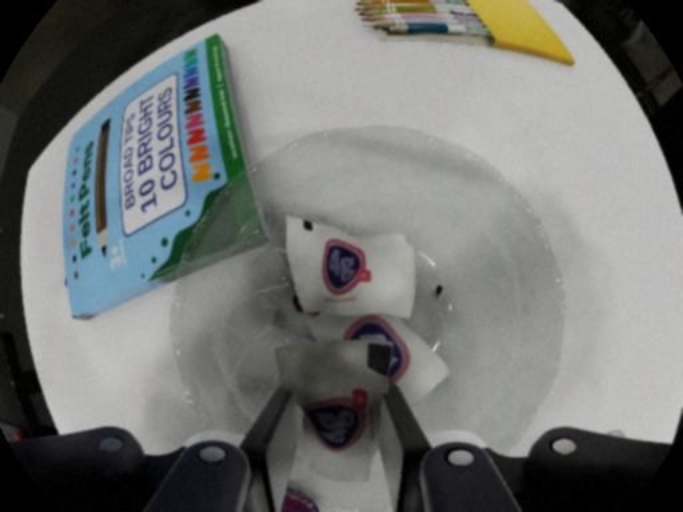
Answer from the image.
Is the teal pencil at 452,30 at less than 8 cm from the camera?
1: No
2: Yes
1
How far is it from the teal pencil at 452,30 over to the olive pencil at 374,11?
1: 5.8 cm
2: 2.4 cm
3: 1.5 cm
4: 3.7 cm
1
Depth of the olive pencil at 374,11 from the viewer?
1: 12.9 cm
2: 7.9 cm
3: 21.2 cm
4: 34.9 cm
1
